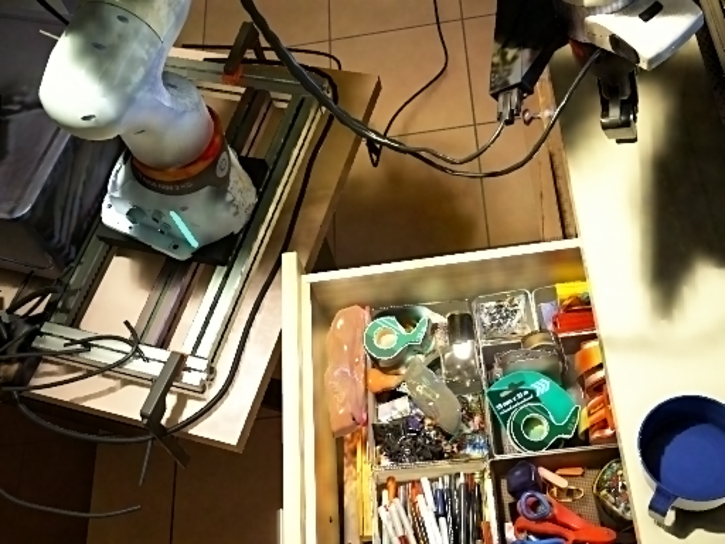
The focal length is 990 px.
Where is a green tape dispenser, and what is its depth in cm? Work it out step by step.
Position in the image: (531, 415)
Edge pixels: (518, 372), (554, 440)
Span in pixels = sqrt((554 - 518)^2 + (440 - 372)^2) = 77 px
True span: about 9.6 cm
Depth = focal length * true span / span in pixels = 990 * 9.6 / 77 = 123.4 cm
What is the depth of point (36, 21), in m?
1.442
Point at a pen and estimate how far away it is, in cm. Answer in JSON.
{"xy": [477, 489], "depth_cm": 119.0}
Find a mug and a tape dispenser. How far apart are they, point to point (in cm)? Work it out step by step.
Mug: at (674, 469), depth: about 99.7 cm
Tape dispenser: at (394, 343), depth: about 128.9 cm
Offset across the image: about 29.1 cm
Depth offset = 128.9 - 99.7 = 29.2 cm
Straight-line distance = sqrt(offset across the image^2 + depth offset^2) = sqrt(29.1^2 + 29.2^2) = 41.2 cm
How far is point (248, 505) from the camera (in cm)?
205.1
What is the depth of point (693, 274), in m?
1.107
